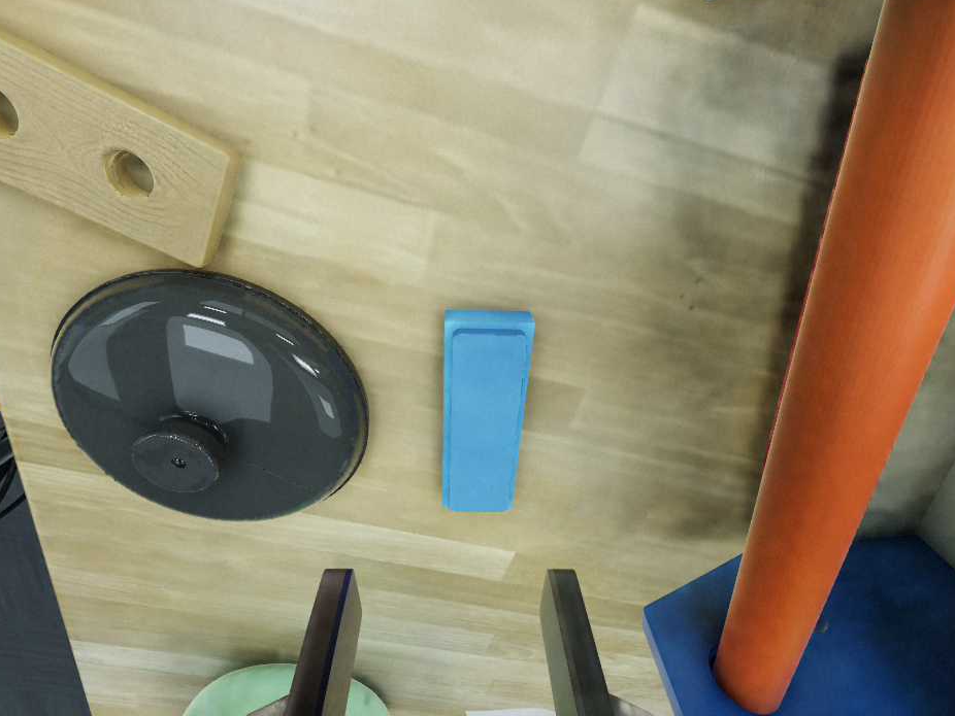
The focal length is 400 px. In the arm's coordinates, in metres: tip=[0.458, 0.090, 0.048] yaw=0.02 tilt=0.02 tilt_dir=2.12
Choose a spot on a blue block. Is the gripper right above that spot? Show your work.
Blue block: pixel (500, 339)
Spot straight below the gripper: (452, 427)
Gap right in the image ≈ 0.017 m
Gap up in the image ≈ 0.039 m
Image right, in the arm's axes = (cos(yaw), sin(yaw)) = (cos(0.02), sin(0.02)) = (1.000, 0.020)
Image up, in the arm's axes = (-sin(yaw), cos(yaw)) = (-0.020, 1.000)
Move = gap right × image right + gap up × image up = 0.017 × (1.000, 0.020) + 0.039 × (-0.020, 1.000) = (0.016, 0.039) m
Goal = tip + move = (0.458, 0.090) + (0.016, 0.039) = (0.474, 0.129) m
Distance to move = √(0.016² + 0.039²) = 0.042 m
Lined up (within 0.02 m)? 0.042 ≥ 0.02, so no
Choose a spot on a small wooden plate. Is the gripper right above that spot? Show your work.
Small wooden plate: pixel (54, 148)
Spot straight below the gripper: (452, 427)
Gap right in the image ≈ -0.114 m
Gap up in the image ≈ 0.099 m
Image right, in the arm's axes = (cos(yaw), sin(yaw)) = (cos(0.02), sin(0.02)) = (1.000, 0.020)
Image up, in the arm's axes = (-sin(yaw), cos(yaw)) = (-0.020, 1.000)
Move = gap right × image right + gap up × image up = -0.114 × (1.000, 0.020) + 0.099 × (-0.020, 1.000) = (-0.116, 0.097) m
Goal = tip + move = (0.458, 0.090) + (-0.116, 0.097) = (0.342, 0.187) m
Distance to move = √((-0.116)² + 0.097²) = 0.151 m
Lined up (within 0.02 m)? 0.151 ≥ 0.02, so no
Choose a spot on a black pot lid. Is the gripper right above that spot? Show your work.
Black pot lid: pixel (231, 371)
Spot straight below the gripper: (452, 427)
Gap right in the image ≈ -0.077 m
Gap up in the image ≈ 0.028 m
Image right, in the arm's axes = (cos(yaw), sin(yaw)) = (cos(0.02), sin(0.02)) = (1.000, 0.020)
Image up, in the arm's axes = (-sin(yaw), cos(yaw)) = (-0.020, 1.000)
Move = gap right × image right + gap up × image up = -0.077 × (1.000, 0.020) + 0.028 × (-0.020, 1.000) = (-0.078, 0.026) m
Goal = tip + move = (0.458, 0.090) + (-0.078, 0.026) = (0.380, 0.116) m
Distance to move = √((-0.078)² + 0.026²) = 0.082 m
Lined up (within 0.02 m)? 0.082 ≥ 0.02, so no
